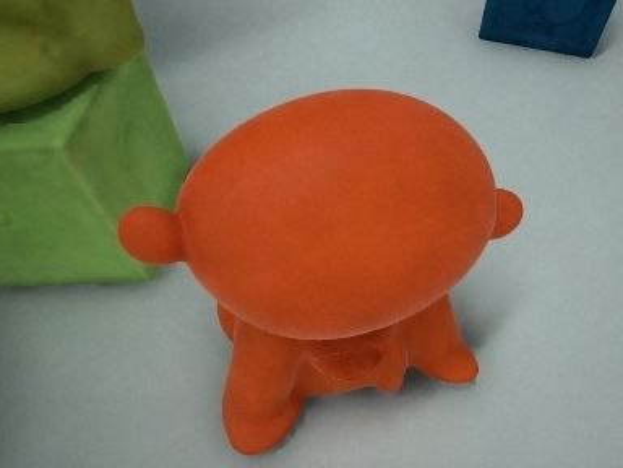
The image puts the spot at pixel (93, 411) at a depth of 11.5 centimetres.
The image puts the red toy at (296, 207) at a depth of 5.2 centimetres.
The image puts the spot at pixel (192, 449) at a depth of 10.7 centimetres.
The image puts the spot at pixel (325, 364) at a depth of 9.1 centimetres.
